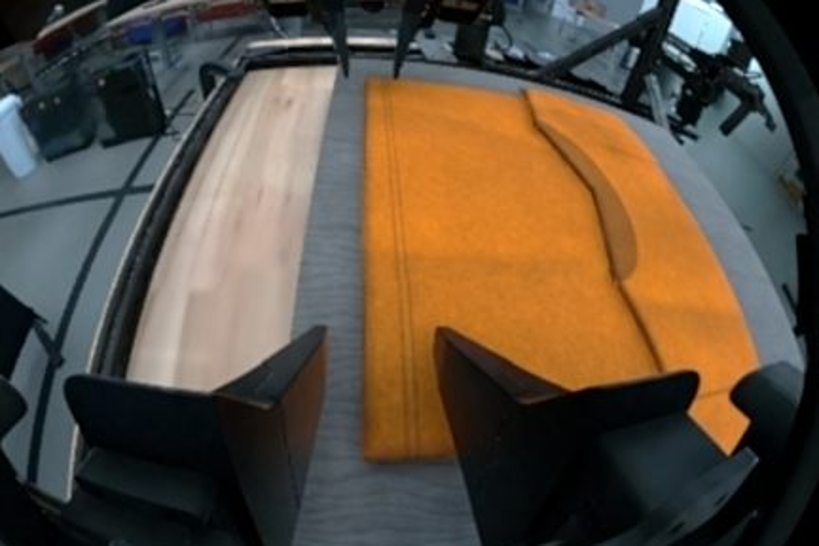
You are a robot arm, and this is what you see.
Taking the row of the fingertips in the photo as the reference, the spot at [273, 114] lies above it.
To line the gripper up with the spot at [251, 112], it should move 0.141 meters left and 0.129 meters up.
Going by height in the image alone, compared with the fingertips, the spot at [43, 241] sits higher.
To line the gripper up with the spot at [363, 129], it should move 0.005 meters left and 0.081 meters up.
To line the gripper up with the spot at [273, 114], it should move 0.111 meters left and 0.123 meters up.
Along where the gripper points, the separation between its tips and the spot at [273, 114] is 0.315 meters.
